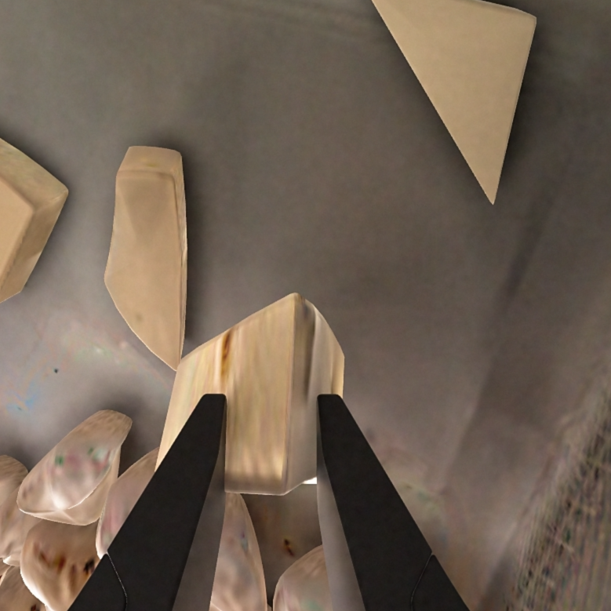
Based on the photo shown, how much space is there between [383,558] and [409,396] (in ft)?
0.332

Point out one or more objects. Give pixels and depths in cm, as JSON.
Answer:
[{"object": "tofu triangle", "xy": [6, 191], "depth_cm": 18.4}]

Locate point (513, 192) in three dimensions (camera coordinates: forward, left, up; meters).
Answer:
(0.149, -0.051, 0.028)

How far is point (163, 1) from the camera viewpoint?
0.536 feet

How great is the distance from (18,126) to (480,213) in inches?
5.99

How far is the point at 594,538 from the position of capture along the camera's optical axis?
0.145 m

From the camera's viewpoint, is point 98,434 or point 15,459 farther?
point 15,459

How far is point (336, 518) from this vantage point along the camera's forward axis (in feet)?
0.288

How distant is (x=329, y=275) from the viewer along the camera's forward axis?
0.569ft

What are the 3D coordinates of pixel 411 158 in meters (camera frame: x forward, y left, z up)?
(0.155, -0.027, 0.038)

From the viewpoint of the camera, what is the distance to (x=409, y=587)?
75 mm

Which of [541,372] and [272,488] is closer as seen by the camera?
[272,488]

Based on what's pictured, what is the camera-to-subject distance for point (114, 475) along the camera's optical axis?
0.213 m

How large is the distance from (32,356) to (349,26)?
0.168m

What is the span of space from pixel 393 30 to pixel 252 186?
0.060 meters

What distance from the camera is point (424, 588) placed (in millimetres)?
75

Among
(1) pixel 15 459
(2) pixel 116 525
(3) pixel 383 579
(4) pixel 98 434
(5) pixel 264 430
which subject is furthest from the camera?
(1) pixel 15 459

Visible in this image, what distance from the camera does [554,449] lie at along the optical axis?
0.166 m
